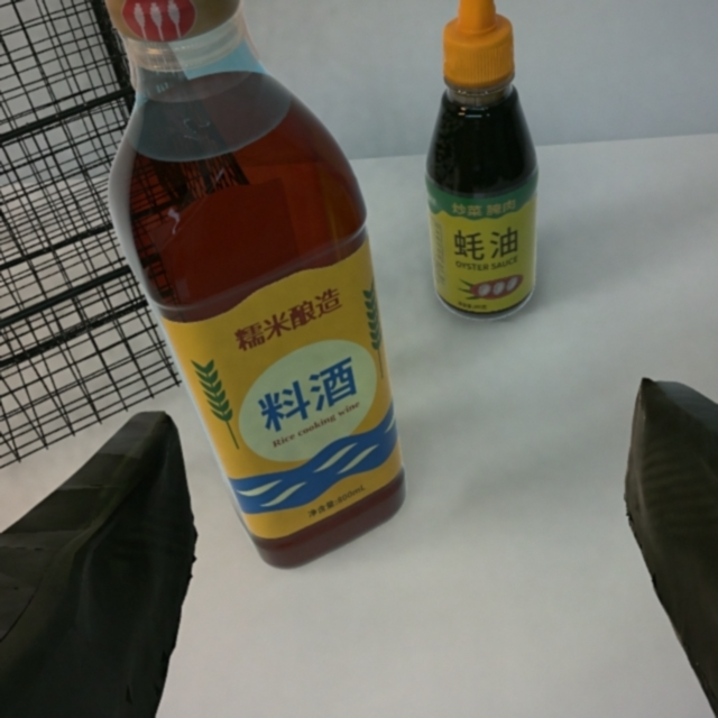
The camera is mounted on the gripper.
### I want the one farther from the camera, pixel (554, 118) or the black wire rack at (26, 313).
pixel (554, 118)

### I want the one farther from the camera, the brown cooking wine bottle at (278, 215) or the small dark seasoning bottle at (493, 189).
small dark seasoning bottle

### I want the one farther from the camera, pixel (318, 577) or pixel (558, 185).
pixel (558, 185)

